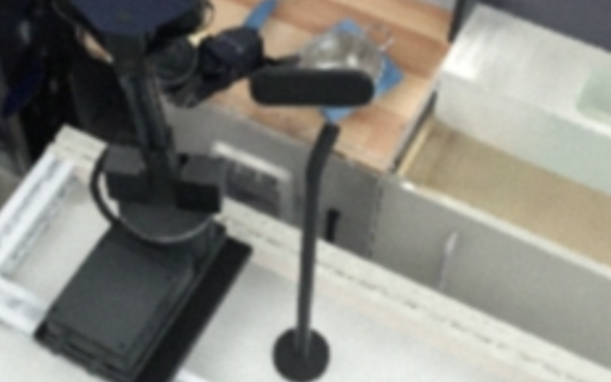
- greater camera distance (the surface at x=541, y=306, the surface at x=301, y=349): the surface at x=541, y=306
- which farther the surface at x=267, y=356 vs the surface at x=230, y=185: the surface at x=230, y=185
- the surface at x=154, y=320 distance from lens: 97.9 centimetres
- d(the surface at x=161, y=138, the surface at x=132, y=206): 13.3 centimetres
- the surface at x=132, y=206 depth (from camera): 99.4 centimetres
